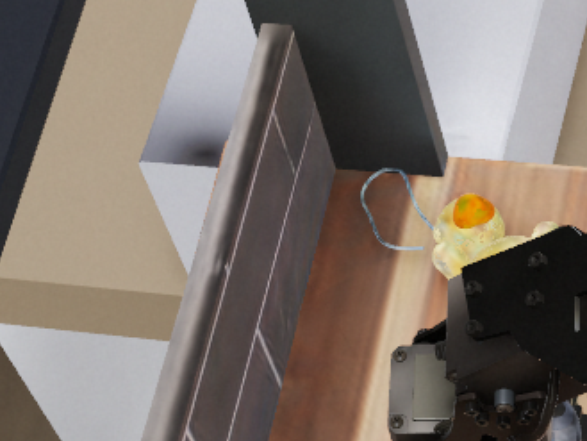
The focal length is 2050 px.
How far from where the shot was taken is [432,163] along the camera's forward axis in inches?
33.54

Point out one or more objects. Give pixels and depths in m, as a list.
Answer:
- yellow plush duck (471, 224): 0.808 m

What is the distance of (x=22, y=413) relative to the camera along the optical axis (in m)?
1.28

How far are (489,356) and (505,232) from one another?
0.29 metres

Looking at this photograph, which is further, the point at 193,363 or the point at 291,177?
the point at 291,177

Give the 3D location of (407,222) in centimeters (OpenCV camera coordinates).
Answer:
(4.7, 0.1, 85.1)

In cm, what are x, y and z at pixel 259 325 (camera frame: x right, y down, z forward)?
(-1.3, 4.0, 78.2)

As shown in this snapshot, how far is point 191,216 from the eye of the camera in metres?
0.95

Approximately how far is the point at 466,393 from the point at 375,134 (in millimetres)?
294

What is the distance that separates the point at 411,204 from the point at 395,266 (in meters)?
0.03

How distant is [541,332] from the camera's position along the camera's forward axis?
53.3 centimetres

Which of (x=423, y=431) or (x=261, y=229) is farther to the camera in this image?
(x=261, y=229)

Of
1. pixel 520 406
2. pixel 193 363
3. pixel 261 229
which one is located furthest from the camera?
pixel 261 229

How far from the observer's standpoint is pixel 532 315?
21.21 inches

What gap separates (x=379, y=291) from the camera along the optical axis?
0.83 meters

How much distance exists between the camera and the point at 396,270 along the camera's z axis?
839mm

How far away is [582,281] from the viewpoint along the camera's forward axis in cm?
53.0

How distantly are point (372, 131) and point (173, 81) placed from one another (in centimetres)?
13.1
